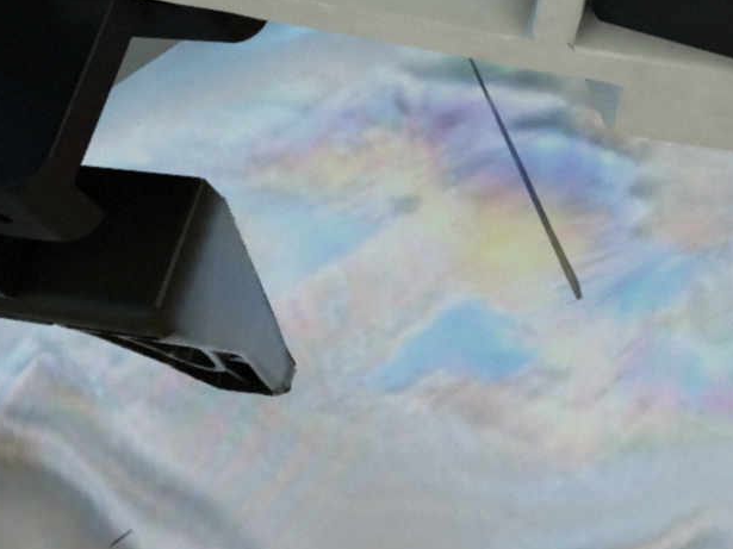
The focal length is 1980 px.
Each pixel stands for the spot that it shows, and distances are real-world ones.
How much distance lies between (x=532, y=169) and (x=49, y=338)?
10.2cm

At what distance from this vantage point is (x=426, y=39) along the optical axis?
0.21 meters

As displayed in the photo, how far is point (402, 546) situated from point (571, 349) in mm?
46

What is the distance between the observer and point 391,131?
0.39m

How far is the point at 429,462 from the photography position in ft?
1.16

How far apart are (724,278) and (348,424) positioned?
0.238 feet

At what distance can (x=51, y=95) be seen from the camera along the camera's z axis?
0.695 ft

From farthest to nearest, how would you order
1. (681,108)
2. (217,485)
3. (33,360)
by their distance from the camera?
(33,360) > (217,485) > (681,108)

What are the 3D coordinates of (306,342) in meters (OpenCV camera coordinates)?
(-0.011, 0.013, 0.371)

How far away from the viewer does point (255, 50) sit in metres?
0.43

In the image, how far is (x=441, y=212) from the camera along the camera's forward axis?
1.237 feet

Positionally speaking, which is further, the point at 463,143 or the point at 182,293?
the point at 463,143

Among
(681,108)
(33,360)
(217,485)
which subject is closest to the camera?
(681,108)

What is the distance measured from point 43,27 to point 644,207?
17.4 centimetres

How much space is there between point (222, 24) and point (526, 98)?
15.6 cm

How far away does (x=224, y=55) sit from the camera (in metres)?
0.44

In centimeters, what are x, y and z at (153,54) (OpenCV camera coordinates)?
(-7.4, -7.6, 68.4)

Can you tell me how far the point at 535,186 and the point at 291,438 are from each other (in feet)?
0.22

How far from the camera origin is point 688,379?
34.4 centimetres

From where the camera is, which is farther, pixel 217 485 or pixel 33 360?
pixel 33 360

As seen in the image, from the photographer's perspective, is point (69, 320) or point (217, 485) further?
point (217, 485)

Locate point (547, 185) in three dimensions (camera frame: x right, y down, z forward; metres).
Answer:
(0.034, -0.017, 0.374)

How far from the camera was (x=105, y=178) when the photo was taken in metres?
0.24
